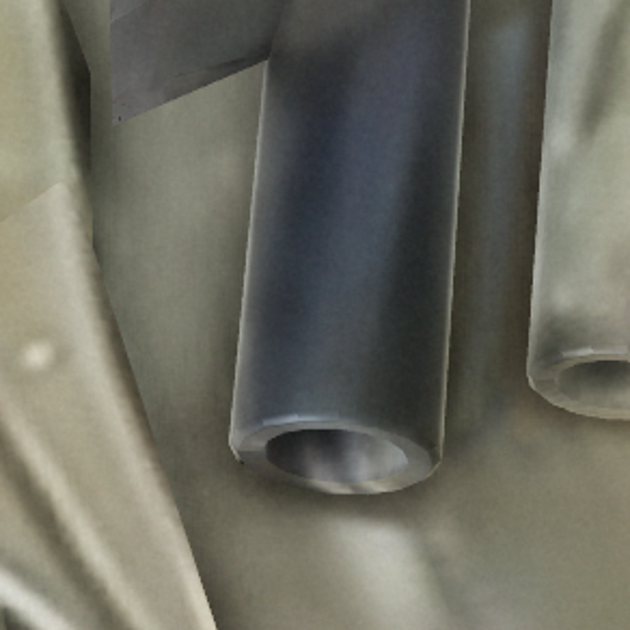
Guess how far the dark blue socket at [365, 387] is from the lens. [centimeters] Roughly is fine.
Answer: 31 cm
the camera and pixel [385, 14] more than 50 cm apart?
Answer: no
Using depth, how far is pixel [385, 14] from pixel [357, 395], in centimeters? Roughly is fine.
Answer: 5 cm
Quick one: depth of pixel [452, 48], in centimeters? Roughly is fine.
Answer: 33 cm
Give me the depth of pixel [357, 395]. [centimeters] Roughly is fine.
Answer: 31 cm
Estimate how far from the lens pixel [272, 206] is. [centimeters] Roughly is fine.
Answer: 32 cm
